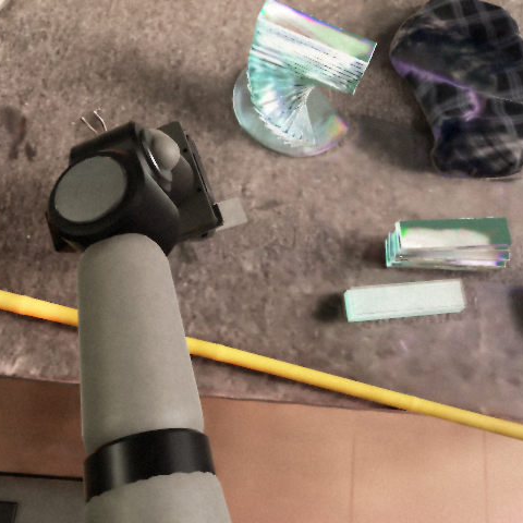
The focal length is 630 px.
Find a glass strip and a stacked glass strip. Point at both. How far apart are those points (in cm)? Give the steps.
Glass strip: at (404, 292), depth ≈ 63.7 cm
Stacked glass strip: at (429, 240), depth ≈ 63.6 cm
Offset in the image plane ≈ 5.9 cm
Depth offset = 63.7 - 63.6 = 0.1 cm
Distance = sqrt(offset in the image plane^2 + depth offset^2) = sqrt(5.9^2 + 0.1^2) = 5.9 cm
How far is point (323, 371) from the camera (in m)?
0.62
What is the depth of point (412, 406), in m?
0.60
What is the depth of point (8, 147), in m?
0.65
